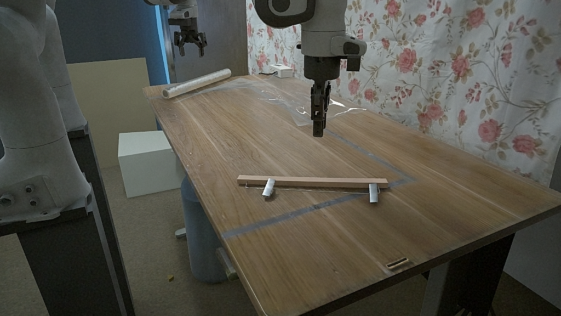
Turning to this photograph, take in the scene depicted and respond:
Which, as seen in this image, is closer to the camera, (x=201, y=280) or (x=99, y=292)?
(x=99, y=292)

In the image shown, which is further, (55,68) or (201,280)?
(201,280)

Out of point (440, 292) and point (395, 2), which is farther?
point (395, 2)

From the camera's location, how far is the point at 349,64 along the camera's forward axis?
689 millimetres

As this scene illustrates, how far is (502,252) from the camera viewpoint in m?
1.050

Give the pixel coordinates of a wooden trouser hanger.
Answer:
[382, 182]

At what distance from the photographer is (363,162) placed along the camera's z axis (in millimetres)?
964

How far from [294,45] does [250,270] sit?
4.593ft

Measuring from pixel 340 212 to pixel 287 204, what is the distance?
0.380ft

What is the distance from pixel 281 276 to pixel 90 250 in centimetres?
47.8

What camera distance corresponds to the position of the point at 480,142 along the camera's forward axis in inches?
38.85

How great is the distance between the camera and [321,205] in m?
0.778

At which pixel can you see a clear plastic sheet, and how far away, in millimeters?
(290,103), 1264 millimeters

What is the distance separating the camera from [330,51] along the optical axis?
69.3cm

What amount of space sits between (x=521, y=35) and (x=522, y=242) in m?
1.218

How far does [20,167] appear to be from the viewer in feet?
2.270

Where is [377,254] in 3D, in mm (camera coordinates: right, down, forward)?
(172, 170, 636)

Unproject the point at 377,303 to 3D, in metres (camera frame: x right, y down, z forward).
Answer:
(0.439, 0.658, 1.629)

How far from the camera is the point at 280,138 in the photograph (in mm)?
1120
